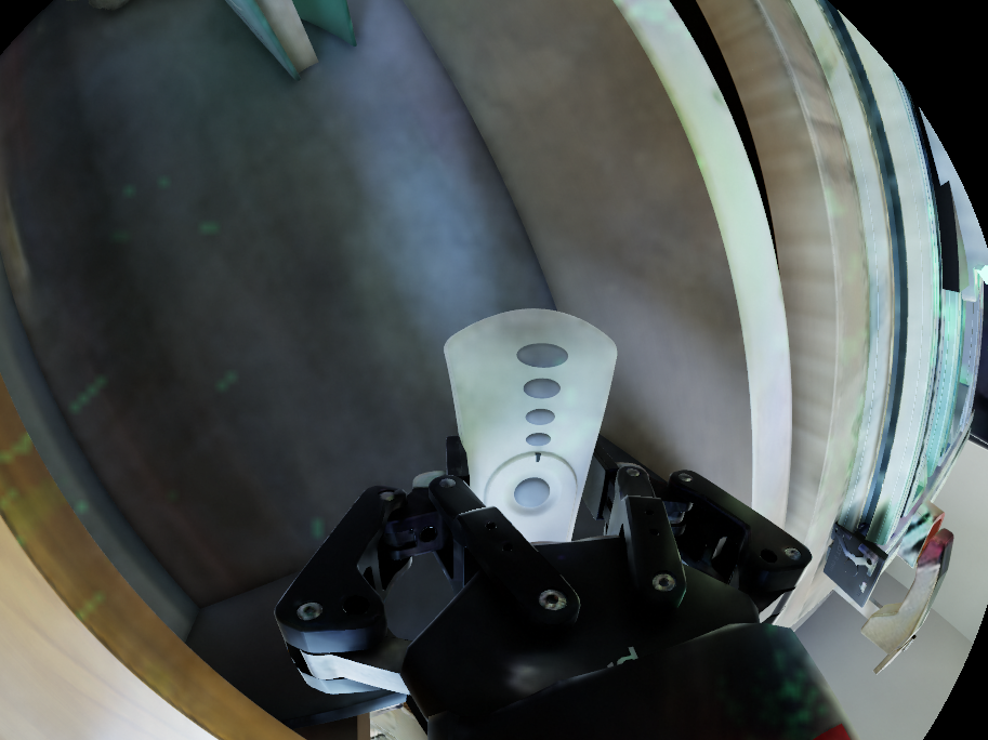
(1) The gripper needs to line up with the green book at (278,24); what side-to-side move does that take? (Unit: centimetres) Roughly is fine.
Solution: About 13 cm left.
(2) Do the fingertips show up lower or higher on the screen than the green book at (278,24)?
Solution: The fingertips are lower in the frame.
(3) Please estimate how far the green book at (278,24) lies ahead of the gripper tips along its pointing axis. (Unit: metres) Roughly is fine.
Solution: 0.06 m in the pointing direction.
